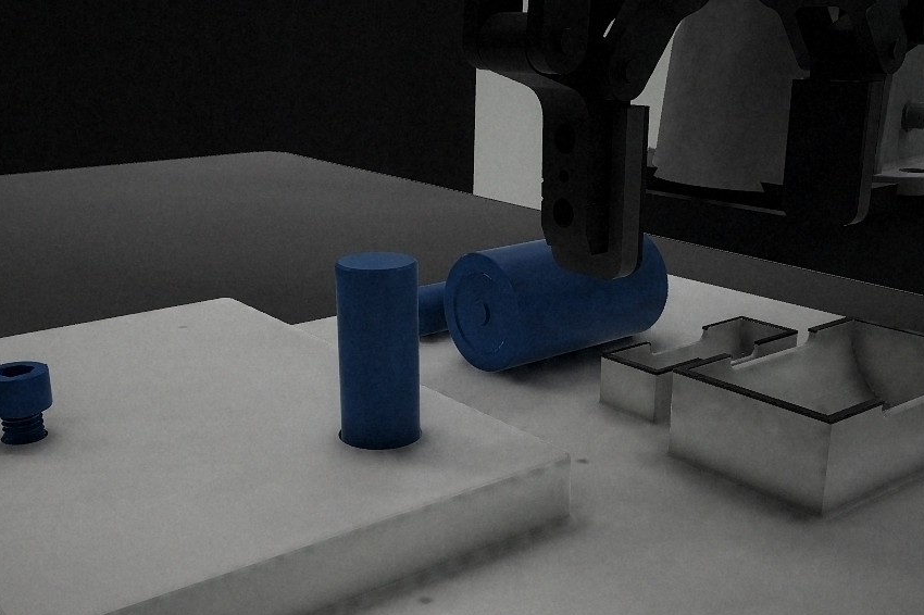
| the blue peg at (383, 344) measured width (centimetres) | 1.6 |
| the blue peg at (383, 344) maximum length (centimetres) | 3.9 |
| measured depth of the blue peg at (383, 344) (centimetres) | 19.8 |
| straight-line distance the blue peg at (383, 344) to the small blue fastener at (13, 391) (centimetres) | 7.4 |
